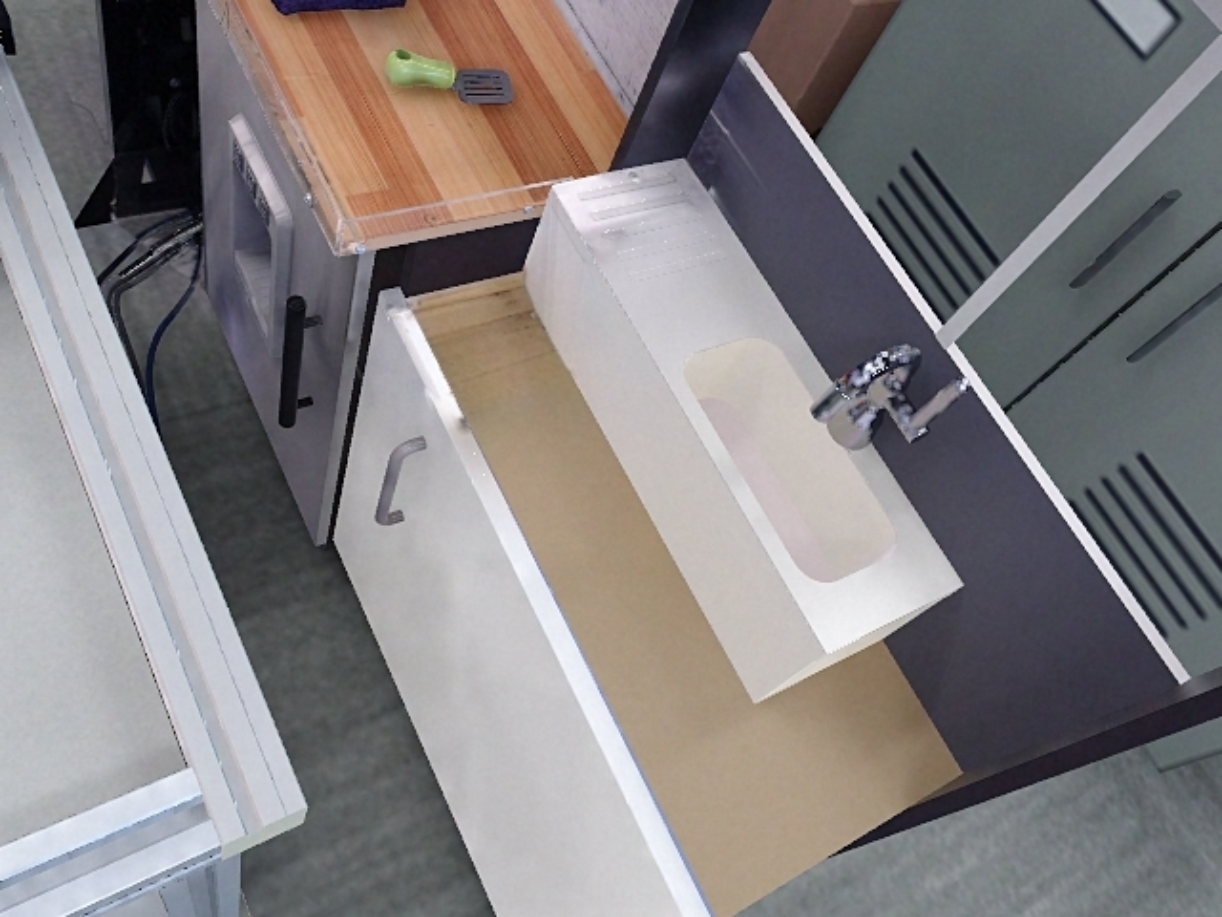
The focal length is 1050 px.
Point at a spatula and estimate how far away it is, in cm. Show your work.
Location: (407, 73)
Edges: (385, 66), (511, 91)
Size in pixels = √((511 - 385)² + (91 - 66)²) = 128 px
Real size ≈ 9.0 cm
Depth = focal length · real size / size in pixels = 1050 · 9.0 / 128 = 73.8 cm
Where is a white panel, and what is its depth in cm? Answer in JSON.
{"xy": [464, 698], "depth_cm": 83.8}
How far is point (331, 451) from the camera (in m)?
0.906
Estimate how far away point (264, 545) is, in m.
1.084
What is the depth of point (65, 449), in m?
0.583
